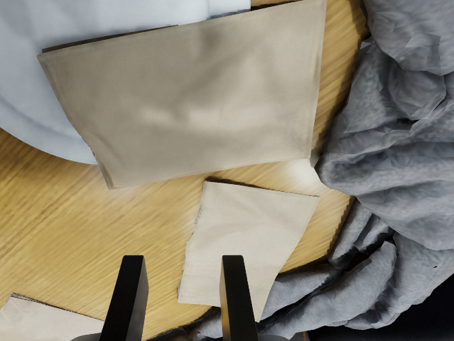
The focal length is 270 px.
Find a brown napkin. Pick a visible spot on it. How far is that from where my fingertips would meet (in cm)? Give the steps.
Where the fingertips would meet: at (184, 271), depth ~ 10.2 cm
Brown napkin: at (204, 99), depth ~ 17.2 cm
Forward = object depth - fingertip depth = 17.2 - 10.2 = 7.0 cm
Right of the fingertips ~ 1.0 cm
Down from the fingertips ~ -8.3 cm
Distance = sqrt(forward**2 + right**2 + down**2) = sqrt(7.0**2 + 1.0**2 + (-8.3)**2) = 10.9 cm
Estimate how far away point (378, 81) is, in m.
0.167
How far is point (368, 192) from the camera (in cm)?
20.6
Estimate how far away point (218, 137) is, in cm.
19.2
